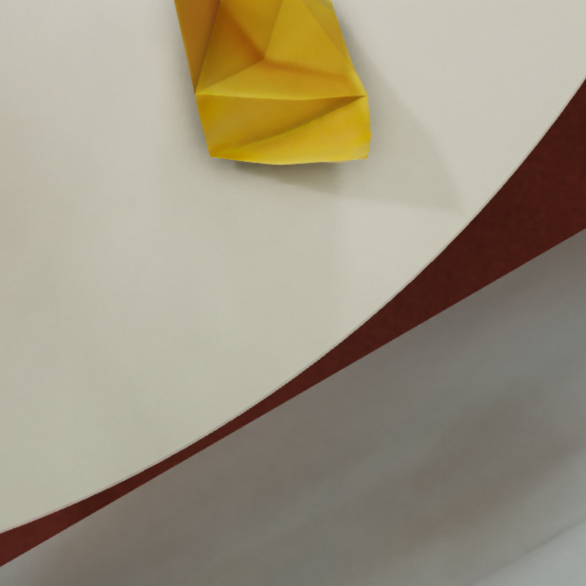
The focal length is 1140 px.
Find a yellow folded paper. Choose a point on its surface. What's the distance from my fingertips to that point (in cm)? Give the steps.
Where the fingertips would meet: at (194, 301), depth ~ 11.5 cm
Yellow folded paper: at (267, 74), depth ~ 36.0 cm
Ahead = object depth - fingertip depth = 36.0 - 11.5 = 24.5 cm
Right of the fingertips ~ 3.4 cm
Down from the fingertips ~ -8.5 cm
Distance = sqrt(ahead**2 + right**2 + down**2) = sqrt(24.5**2 + 3.4**2 + (-8.5)**2) = 26.2 cm
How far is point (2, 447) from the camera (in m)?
0.390
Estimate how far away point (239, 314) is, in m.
0.388
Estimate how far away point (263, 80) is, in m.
0.358
